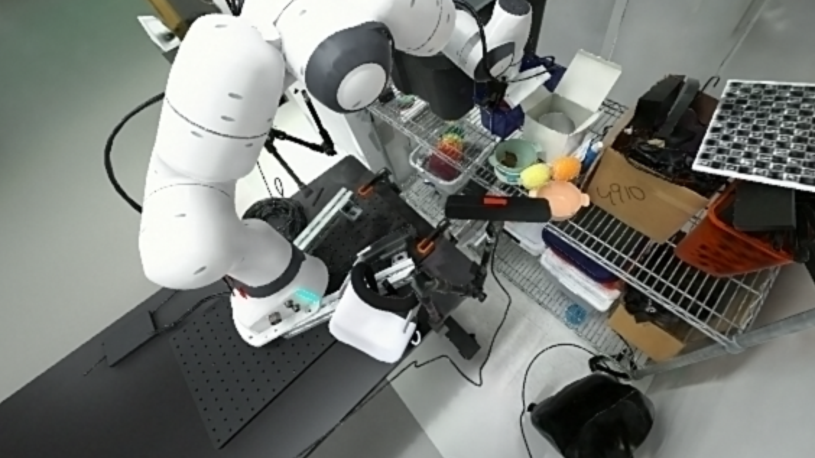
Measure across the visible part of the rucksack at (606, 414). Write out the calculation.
Actual size ≈ 29.4 cm
Opposite edges: (560, 454), (637, 389)
Apparent size = sqrt((637 - 560)^2 + (454 - 389)^2) = 101 px
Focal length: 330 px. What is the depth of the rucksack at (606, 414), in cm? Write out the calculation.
Depth = focal length * actual size / apparent size = 330 * 29.4 / 101 = 96.1 cm
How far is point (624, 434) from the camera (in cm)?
92.0
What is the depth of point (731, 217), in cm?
66.4
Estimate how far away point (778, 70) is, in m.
1.23
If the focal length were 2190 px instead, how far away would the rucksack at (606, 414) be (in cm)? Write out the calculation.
Depth = focal length * actual size / apparent size = 2190 * 29.4 / 101 = 637.5 cm
